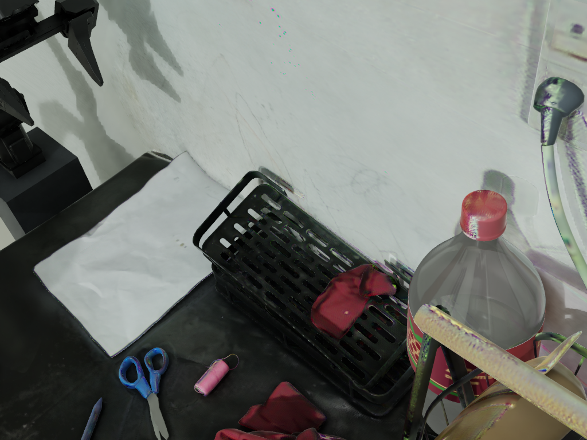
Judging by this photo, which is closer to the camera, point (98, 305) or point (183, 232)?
point (98, 305)

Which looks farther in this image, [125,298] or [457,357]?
[125,298]

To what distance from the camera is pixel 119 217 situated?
0.991 metres

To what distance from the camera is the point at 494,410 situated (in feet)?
1.486

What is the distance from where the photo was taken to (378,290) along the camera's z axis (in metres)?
0.787

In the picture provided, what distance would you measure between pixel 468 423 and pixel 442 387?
5.39 inches

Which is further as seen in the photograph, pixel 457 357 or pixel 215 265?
pixel 215 265

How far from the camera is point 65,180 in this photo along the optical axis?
1139mm

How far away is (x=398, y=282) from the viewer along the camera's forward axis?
77.9 cm

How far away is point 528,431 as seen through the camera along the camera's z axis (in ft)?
1.463

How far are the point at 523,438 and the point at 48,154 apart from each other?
3.130 feet

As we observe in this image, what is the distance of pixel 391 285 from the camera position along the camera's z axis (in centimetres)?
78.4

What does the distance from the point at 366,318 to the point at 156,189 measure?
393 millimetres

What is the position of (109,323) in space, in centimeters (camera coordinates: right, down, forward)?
(-24.5, 13.8, 87.2)

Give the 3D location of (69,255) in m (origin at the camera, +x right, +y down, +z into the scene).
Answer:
(-0.326, 0.051, 0.952)

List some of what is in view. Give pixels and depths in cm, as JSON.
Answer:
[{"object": "blue handled scissors", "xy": [155, 413], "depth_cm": 77.8}, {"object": "black slotted rack", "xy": [387, 357], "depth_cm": 76.2}, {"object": "white sheet", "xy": [156, 234], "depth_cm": 97.1}, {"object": "red fabric scrap", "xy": [351, 295], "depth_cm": 80.1}]

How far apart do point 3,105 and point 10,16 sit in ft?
0.310

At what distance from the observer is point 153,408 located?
782 mm
